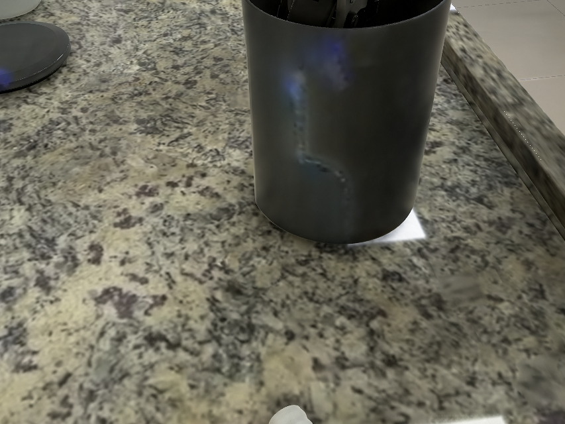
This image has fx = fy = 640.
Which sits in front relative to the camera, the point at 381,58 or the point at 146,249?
Looks like the point at 381,58.
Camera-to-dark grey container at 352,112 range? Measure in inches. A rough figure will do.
Maybe 15 inches.
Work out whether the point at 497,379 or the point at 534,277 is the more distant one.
It's the point at 534,277.
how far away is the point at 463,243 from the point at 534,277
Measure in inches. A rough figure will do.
Looks like 2 inches.
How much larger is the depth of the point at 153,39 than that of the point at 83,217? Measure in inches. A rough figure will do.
Approximately 9 inches.
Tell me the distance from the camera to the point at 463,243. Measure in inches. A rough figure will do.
18 inches, roughly.
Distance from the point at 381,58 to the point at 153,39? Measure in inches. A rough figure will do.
Somewhere around 16 inches.
